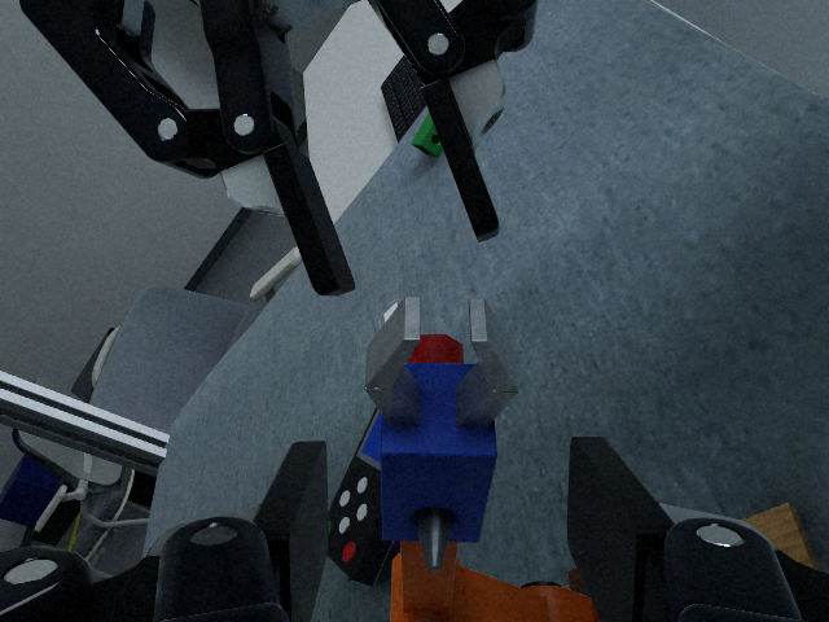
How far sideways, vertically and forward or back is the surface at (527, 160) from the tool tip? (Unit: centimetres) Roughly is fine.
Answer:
8 cm right, 8 cm up and 39 cm forward, gripper frame.
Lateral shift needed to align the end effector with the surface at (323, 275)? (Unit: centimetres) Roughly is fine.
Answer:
Probably 3 cm left.
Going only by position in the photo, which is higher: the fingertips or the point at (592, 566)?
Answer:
The fingertips are higher in the photo.
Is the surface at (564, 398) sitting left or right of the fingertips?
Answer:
Easy: right.
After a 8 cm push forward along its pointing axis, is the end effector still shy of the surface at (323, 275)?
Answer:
No.
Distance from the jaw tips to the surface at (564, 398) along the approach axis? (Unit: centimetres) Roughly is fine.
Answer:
Roughly 23 cm.
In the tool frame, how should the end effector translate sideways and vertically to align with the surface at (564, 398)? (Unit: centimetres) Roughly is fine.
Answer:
The alignment correction needed for the surface at (564, 398) in the end effector's frame is 7 cm right and 5 cm down.
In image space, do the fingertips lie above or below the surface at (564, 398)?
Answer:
The fingertips appear below the surface at (564, 398) in the picture.
